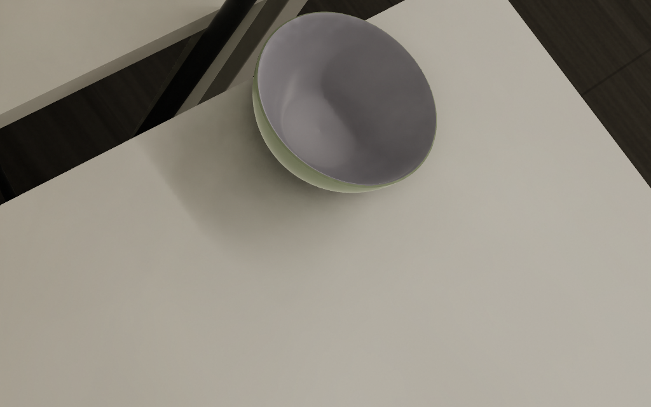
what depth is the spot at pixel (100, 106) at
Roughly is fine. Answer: Approximately 170 cm.
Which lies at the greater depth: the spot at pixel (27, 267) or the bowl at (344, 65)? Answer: The bowl at (344, 65).
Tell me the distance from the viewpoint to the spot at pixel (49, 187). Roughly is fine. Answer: Approximately 81 cm.
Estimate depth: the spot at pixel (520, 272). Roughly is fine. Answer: Approximately 92 cm.
